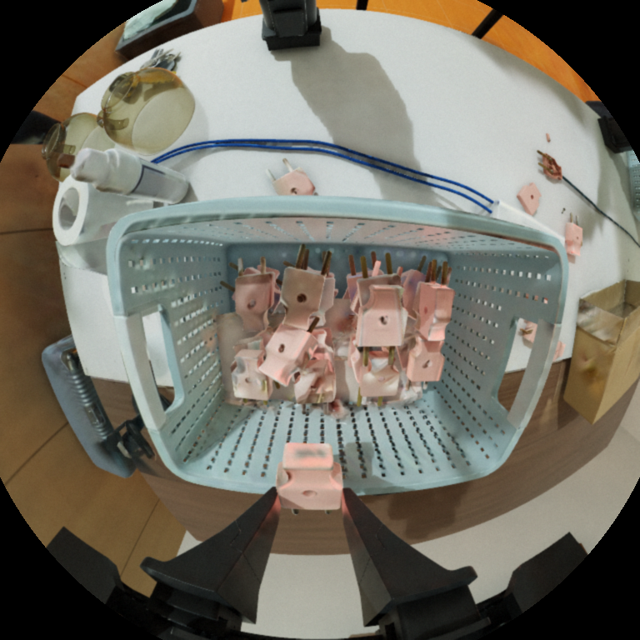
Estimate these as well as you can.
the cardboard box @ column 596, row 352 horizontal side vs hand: right
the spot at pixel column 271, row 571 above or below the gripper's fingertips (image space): below
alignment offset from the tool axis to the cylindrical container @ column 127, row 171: 13.7 cm to the left, 19.1 cm up
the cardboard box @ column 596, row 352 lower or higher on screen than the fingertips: higher
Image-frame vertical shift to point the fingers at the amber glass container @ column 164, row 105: up
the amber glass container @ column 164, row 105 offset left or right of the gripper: 14.4 cm to the left
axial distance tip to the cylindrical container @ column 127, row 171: 4.5 cm
